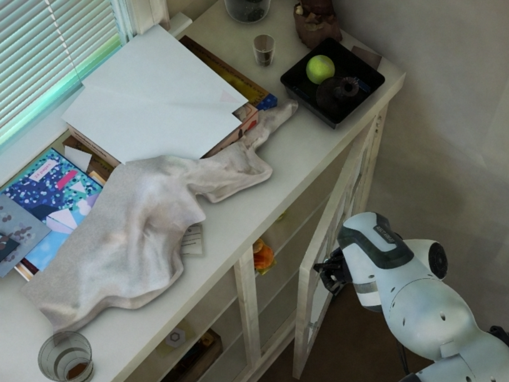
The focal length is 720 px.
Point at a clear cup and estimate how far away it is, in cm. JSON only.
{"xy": [65, 352], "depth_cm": 130.3}
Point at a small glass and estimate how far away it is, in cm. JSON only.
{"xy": [266, 46], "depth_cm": 164.3}
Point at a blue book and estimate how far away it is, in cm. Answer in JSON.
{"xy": [48, 201], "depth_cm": 140.3}
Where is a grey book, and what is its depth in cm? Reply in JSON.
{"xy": [10, 225], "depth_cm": 137.3}
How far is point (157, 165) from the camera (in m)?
1.380
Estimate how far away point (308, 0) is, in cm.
158.8
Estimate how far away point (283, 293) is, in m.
2.474
